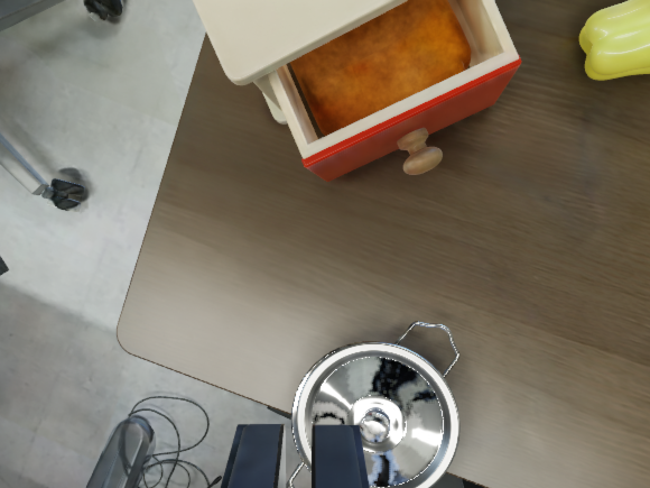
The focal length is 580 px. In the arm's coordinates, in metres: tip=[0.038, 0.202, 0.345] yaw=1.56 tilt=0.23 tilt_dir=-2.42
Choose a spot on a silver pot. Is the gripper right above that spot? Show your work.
Silver pot: pixel (295, 403)
Spot straight below the gripper: (379, 312)
Gap right in the picture ≈ -0.050 m
Gap up in the picture ≈ -0.054 m
Picture right, in the arm's axes = (cos(yaw), sin(yaw)) = (cos(1.56), sin(1.56)) = (0.011, 1.000)
Picture up, in the arm's axes = (-sin(yaw), cos(yaw)) = (-1.000, 0.011)
Move = gap right · picture right + gap up · picture up = -0.050 · (0.011, 1.000) + (-0.054) · (-1.000, 0.011) = (0.053, -0.051) m
New position = tip + move = (0.038, 0.202) + (0.053, -0.051) = (0.091, 0.151) m
Distance to move = √(0.053² + (-0.051)²) = 0.074 m
Lined up (within 0.02 m)? 0.074 ≥ 0.02, so no
